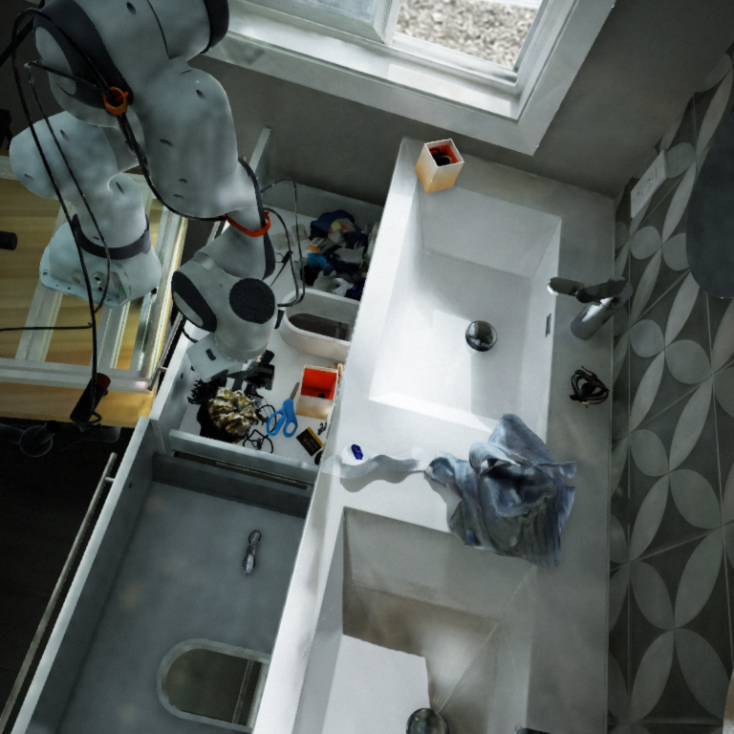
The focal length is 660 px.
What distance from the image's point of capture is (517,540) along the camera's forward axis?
0.96 meters

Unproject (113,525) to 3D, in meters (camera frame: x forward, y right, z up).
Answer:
(1.073, -0.413, -0.257)

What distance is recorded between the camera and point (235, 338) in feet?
3.27

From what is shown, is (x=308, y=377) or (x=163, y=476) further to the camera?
(x=308, y=377)

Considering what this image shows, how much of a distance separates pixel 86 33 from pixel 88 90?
5.4cm

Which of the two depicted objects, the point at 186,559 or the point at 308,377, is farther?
the point at 308,377

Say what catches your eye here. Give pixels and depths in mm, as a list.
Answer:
- translucent wavy strip (355, 456): 1084 mm
- grey blue cloth (501, 494): 1008 mm
- tap (594, 310): 1217 mm

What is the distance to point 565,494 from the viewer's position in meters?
1.08

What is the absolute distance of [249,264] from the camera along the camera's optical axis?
1.03 m

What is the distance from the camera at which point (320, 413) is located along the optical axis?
1.36 metres

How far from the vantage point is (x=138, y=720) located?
109.2 cm

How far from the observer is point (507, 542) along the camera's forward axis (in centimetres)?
96.8

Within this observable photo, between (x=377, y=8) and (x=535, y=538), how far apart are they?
3.429ft

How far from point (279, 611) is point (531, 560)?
48.0 centimetres

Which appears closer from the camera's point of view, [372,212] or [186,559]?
[186,559]

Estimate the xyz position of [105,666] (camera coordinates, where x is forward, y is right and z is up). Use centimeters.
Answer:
(111.9, -44.3, -50.8)

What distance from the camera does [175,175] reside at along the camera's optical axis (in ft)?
2.55

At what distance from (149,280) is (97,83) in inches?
24.53
